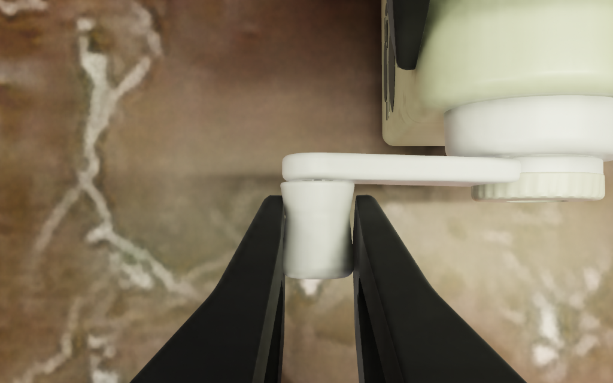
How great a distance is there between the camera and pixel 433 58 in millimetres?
133

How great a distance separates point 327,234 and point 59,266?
10.9cm

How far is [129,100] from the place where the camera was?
20.1 centimetres

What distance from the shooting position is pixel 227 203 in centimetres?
20.0

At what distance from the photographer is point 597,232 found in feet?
0.66

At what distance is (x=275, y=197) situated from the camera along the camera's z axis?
12.5 centimetres

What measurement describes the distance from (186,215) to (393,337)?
0.401 feet

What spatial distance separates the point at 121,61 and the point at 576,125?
129 mm

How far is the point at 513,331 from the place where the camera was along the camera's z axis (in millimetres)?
199

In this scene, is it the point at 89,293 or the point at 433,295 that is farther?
the point at 89,293

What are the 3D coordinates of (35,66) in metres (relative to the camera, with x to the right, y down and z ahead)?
(-0.077, -0.035, 0.201)

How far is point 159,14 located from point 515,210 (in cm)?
11.5

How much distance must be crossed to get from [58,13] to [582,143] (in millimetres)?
148

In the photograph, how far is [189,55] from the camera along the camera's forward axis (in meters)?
0.20

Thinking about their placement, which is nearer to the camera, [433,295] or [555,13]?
[433,295]

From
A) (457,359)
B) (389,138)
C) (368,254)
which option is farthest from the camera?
(389,138)

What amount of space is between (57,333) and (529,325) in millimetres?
132

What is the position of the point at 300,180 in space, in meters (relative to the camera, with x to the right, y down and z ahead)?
(-0.001, -0.002, 0.123)

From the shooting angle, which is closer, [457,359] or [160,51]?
[457,359]

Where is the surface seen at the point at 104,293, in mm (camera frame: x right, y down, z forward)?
(-56, 28, 198)

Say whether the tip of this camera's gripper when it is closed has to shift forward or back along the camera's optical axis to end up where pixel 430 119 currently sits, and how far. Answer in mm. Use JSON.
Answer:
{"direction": "forward", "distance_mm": 18}

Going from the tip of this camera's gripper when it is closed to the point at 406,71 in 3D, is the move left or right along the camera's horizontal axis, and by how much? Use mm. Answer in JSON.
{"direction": "right", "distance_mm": 19}

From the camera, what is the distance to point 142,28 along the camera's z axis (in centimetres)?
20.2

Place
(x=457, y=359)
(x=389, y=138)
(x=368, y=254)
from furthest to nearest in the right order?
(x=389, y=138) → (x=368, y=254) → (x=457, y=359)

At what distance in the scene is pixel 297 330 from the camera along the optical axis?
0.20 m

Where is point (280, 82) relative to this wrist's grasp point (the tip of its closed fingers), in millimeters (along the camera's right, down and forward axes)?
(-10, -36, 69)

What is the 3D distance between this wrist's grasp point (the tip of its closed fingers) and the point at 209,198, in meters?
0.07
